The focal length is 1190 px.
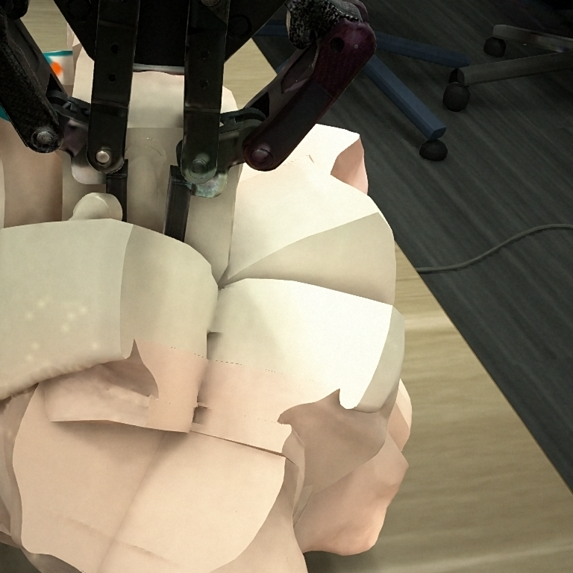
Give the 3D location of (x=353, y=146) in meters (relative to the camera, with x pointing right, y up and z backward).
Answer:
(0.030, 0.062, -0.530)

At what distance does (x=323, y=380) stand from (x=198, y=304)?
1.95 inches

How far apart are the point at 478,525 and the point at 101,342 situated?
0.854 ft

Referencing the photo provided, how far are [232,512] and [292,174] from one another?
14.9cm

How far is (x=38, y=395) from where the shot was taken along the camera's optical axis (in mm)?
368

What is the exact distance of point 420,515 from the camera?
1.788ft

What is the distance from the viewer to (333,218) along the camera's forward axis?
1.403ft

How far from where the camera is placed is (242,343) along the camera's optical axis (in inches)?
15.72

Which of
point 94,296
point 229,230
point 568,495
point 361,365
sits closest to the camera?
point 94,296

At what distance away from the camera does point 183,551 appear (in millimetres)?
357

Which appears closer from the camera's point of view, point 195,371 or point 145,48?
point 145,48

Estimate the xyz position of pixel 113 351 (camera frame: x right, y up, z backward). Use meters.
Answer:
(-0.051, -0.019, -0.348)

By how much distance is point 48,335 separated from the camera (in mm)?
361

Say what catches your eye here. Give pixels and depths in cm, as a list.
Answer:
- chair (434, 128): 236.4 cm

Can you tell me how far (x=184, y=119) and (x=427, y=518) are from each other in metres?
0.251

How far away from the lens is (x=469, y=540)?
1.762ft

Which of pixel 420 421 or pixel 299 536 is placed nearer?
pixel 299 536

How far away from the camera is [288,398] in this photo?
1.254 feet
